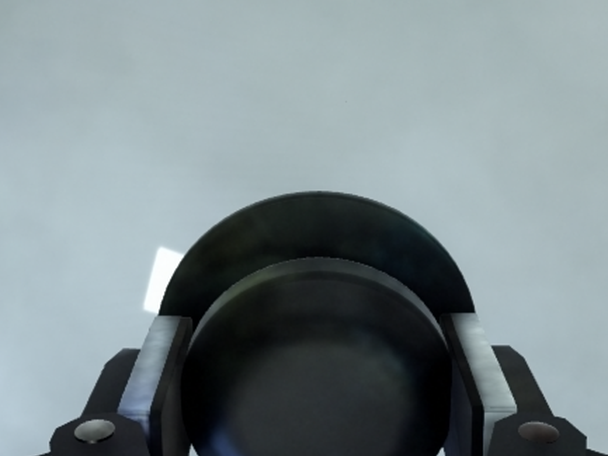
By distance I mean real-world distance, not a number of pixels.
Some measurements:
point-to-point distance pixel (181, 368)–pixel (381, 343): 34 mm
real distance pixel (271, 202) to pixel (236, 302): 23 mm
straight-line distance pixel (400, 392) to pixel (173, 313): 45 mm
